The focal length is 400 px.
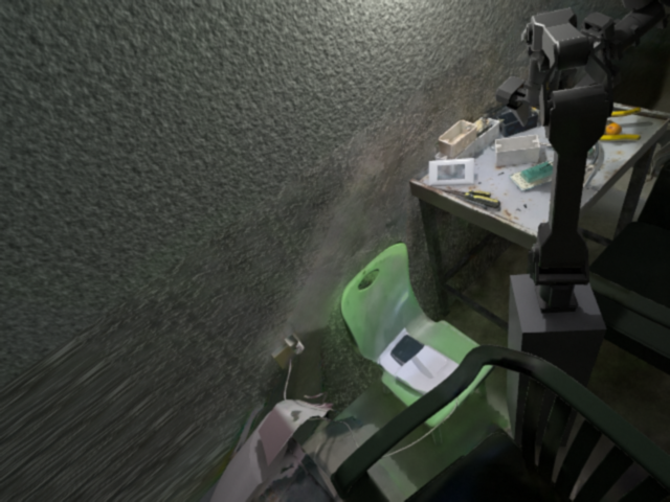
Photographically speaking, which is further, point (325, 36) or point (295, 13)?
point (325, 36)

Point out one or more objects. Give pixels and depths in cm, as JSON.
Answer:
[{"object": "pink white cloth", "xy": [248, 460], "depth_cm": 101.9}, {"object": "white wall box", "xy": [530, 153], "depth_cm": 104.9}, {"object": "cream wall box", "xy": [468, 130], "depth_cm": 113.1}, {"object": "outlet", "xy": [530, 179], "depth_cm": 100.3}, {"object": "armchair", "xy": [499, 481], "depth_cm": 81.7}, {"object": "green plastic chair", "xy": [378, 309], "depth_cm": 123.2}]

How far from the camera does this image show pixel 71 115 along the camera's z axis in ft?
1.941

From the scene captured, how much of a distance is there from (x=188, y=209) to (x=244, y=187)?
0.119 m

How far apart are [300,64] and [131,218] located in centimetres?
42.8

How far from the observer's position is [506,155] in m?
1.068

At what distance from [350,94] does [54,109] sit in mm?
548

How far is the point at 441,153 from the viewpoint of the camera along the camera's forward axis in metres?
1.140

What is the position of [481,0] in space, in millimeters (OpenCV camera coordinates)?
(361, -620, 993)

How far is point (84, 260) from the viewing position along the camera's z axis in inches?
27.29

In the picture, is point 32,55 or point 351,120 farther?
point 351,120

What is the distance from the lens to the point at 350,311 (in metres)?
1.155

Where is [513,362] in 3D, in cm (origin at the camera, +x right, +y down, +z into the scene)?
(32.5, 20.3, 73.1)

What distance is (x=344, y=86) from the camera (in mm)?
861

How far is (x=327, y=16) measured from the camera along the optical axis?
2.512 feet

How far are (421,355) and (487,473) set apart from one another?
0.407m

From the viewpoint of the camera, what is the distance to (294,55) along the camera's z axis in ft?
2.498

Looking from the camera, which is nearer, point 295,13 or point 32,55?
point 32,55
